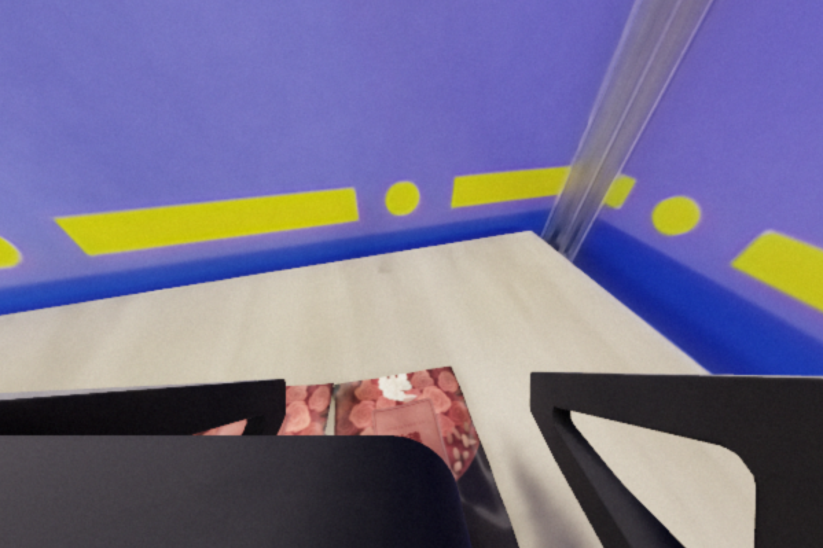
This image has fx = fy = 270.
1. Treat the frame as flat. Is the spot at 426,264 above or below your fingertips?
above
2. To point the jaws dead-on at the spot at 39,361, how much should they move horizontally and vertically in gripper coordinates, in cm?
left by 25.8, then down by 2.1
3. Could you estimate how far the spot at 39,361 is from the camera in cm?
18.7
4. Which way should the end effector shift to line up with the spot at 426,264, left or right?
right
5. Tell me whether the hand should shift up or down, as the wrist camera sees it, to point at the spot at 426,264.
up
